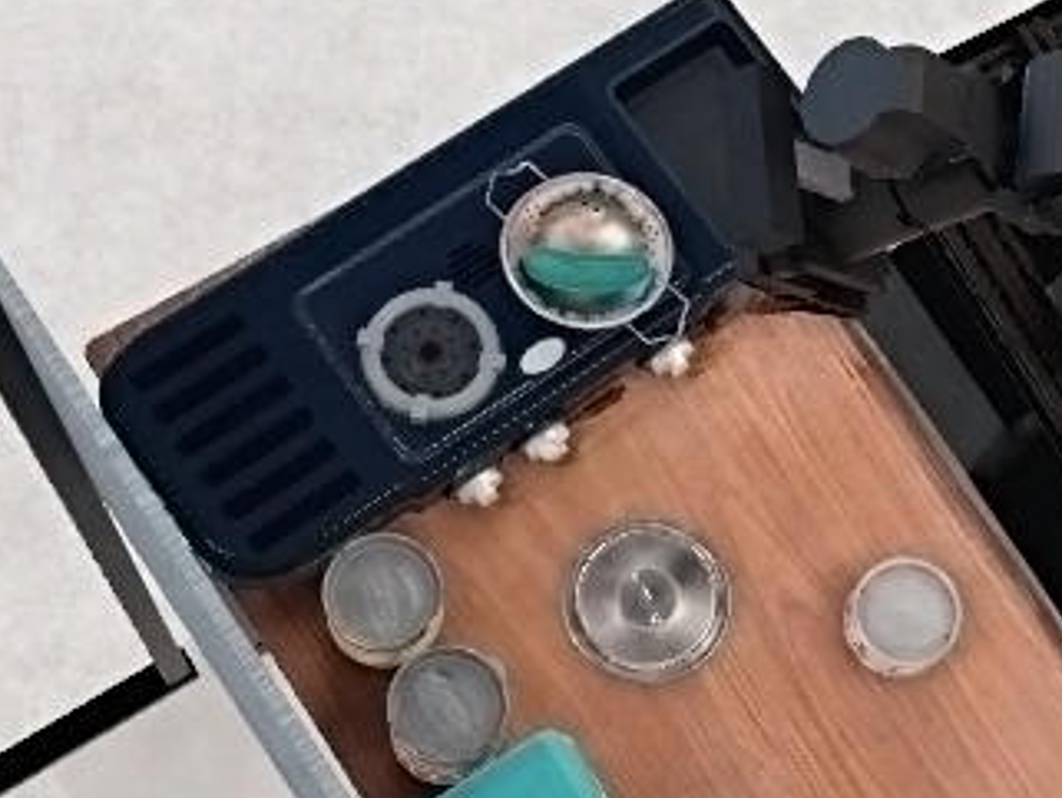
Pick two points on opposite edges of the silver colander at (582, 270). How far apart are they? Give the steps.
Physical size ≈ 9.2 cm
Opposite edges: (571, 327), (603, 175)
Apparent size = √((603 − 571)² + (327 − 175)²) = 155 px
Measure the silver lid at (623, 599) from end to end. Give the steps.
Physical size ≈ 9.9 cm
Opposite edges: (563, 599), (730, 599)
Apparent size = 730 − 563 = 167 px
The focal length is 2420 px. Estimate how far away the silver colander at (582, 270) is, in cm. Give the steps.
Depth = focal length × physical size ÷ apparent size = 2420 × 9.2 ÷ 155 = 143.6 cm
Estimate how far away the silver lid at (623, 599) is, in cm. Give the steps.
Depth = focal length × physical size ÷ apparent size = 2420 × 9.9 ÷ 167 = 143.5 cm
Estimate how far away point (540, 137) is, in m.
1.468
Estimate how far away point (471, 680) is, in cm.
133.6
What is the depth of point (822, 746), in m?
1.436
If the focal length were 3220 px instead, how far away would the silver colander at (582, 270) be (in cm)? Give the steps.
Depth = focal length × physical size ÷ apparent size = 3220 × 9.2 ÷ 155 = 191.1 cm
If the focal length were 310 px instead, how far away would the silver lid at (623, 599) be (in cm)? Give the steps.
Depth = focal length × physical size ÷ apparent size = 310 × 9.9 ÷ 167 = 18.4 cm
